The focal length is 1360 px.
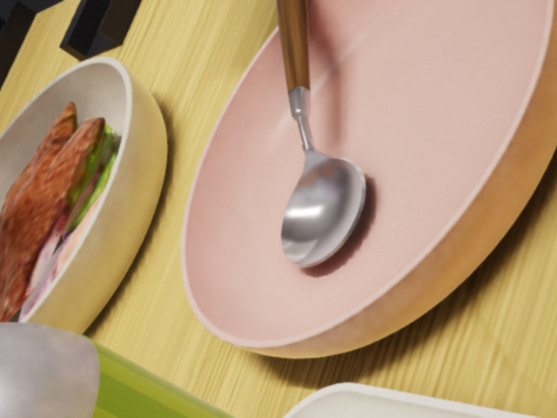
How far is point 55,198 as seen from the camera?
0.730 metres

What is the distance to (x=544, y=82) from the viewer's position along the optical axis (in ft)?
1.470

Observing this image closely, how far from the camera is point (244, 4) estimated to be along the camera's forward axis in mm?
731

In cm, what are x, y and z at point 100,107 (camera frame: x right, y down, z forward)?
(-10.3, -5.9, 78.6)

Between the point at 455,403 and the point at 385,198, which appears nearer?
the point at 455,403

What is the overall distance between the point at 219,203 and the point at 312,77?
0.072m

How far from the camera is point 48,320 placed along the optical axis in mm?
653

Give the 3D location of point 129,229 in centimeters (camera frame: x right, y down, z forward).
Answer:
(-7.3, 1.0, 66.3)

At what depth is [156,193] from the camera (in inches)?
26.78

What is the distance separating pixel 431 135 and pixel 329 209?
5.4cm

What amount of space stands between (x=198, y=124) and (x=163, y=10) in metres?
0.140

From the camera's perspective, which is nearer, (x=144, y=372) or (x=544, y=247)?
(x=144, y=372)

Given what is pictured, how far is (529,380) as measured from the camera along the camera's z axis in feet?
1.401

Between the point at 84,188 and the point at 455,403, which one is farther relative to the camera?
the point at 84,188

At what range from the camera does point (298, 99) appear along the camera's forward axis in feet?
1.851

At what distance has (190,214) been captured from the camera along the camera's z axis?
58.7 cm

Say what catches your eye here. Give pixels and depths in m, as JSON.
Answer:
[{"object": "spoon", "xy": [315, 239], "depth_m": 0.548}]

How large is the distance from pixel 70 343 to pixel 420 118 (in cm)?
21.6
